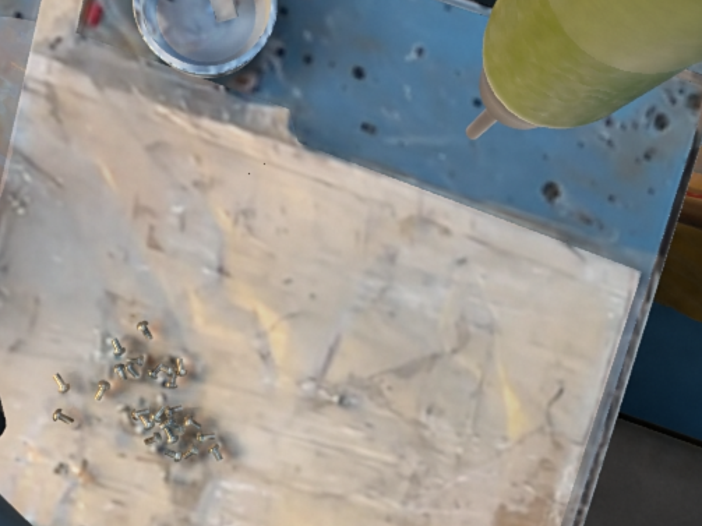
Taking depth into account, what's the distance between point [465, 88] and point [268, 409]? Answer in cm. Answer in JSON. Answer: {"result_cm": 15.2}
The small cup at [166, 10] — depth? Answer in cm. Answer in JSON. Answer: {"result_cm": 46.5}
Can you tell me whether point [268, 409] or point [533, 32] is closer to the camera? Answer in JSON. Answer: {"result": "point [533, 32]"}
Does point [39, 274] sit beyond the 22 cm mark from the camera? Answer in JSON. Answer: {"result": true}
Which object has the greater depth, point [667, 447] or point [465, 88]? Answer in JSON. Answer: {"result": "point [667, 447]"}
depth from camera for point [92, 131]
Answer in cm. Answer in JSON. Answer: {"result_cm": 46.8}
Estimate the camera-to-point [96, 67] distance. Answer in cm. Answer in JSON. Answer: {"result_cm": 46.9}
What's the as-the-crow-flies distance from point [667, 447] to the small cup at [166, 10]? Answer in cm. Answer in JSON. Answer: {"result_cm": 80.5}
